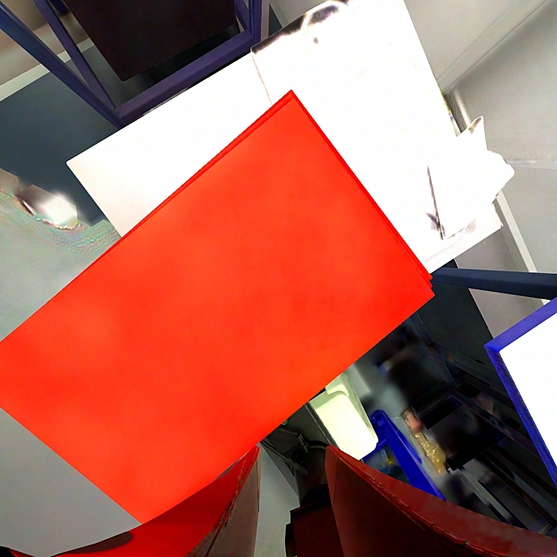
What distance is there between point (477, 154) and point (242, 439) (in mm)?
560

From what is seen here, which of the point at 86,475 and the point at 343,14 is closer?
the point at 86,475

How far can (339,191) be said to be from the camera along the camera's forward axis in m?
0.189

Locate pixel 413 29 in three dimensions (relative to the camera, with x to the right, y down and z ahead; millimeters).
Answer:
(226, -418, 346)

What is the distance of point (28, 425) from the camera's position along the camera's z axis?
0.606 feet

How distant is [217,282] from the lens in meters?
0.188

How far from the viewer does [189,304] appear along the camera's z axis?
18.8cm

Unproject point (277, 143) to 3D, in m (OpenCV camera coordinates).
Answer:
(-0.001, -0.118, 0.181)

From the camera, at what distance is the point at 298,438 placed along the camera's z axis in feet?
0.970

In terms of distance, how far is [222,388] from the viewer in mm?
198

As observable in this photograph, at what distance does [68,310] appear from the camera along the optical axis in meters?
0.179

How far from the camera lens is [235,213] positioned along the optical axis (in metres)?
0.183

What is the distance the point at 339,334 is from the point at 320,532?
19.5 centimetres

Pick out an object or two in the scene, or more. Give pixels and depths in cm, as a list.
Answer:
- crumpled white paper (470,193): 36.8 cm

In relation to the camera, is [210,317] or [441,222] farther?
[441,222]

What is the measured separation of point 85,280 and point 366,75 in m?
0.497

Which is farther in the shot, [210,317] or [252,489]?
[210,317]

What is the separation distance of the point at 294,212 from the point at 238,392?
17.9cm
